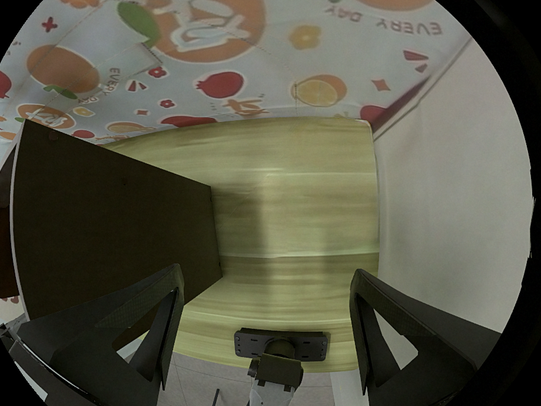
Q: Between the spot at pixel <280, 130> and the spot at pixel <352, 285>, what's closest to the camera?
A: spot at pixel <352, 285>
Q: Give me the depth of the spot at pixel <183, 186>. Use mm. Digits only.
A: 324
Q: The spot at pixel <158, 365> vs the spot at pixel <324, 396>: is the first one nearer the camera? Reply YES or NO.
A: YES
Q: How far is the spot at pixel <148, 237> from where the picture was taken? Use mm. Digits only.
A: 218
Q: what is distance of the spot at pixel <132, 251> to the camera
Use mm. Digits only.
A: 187
